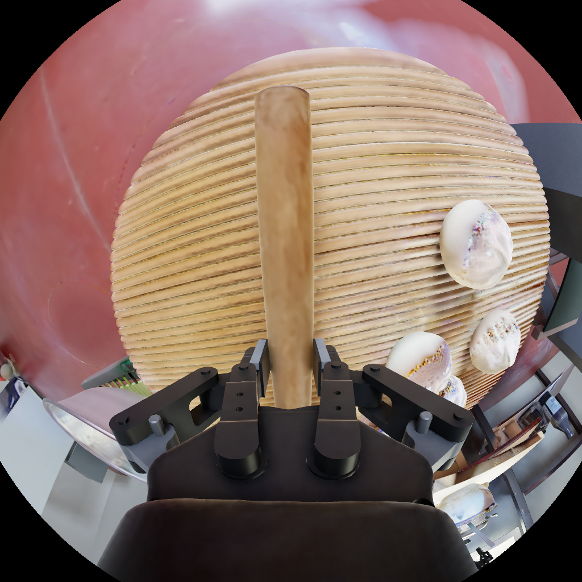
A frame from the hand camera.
Say the depth of the wooden rolling pin at <273, 167>.
1: 9.2 centimeters
2: 26.1 centimeters
3: 44.0 centimeters
4: 15.5 centimeters
=> 1
Depth reading at the spot at <133, 207>?
1: 23.1 centimeters
2: 39.2 centimeters
3: 13.6 centimeters
=> 3
How far off is the dumpling at <468, 226> from whoever took this picture?
1: 7.9 centimeters
2: 5.6 centimeters
3: 11.3 centimeters
4: 4.0 centimeters
=> 3
Compare the spot at <123, 239> with the spot at <516, 311>: which one is closer to the camera?
1: the spot at <123, 239>
2: the spot at <516, 311>
=> 1
What is the distance between the camera and the spot at <250, 257>?
1: 29.5 centimeters
2: 7.8 centimeters
3: 15.1 centimeters
=> 3
